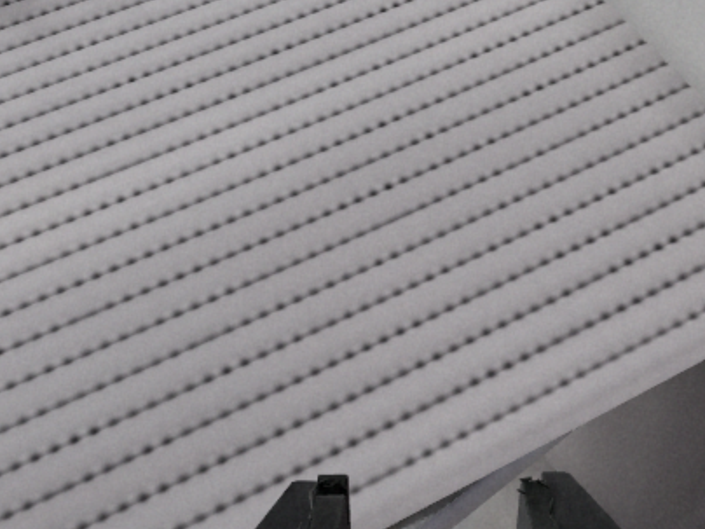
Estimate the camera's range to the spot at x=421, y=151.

Around 26.2 cm.

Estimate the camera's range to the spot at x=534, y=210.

Around 24.9 cm.

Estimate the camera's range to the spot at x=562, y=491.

Around 9.1 cm.

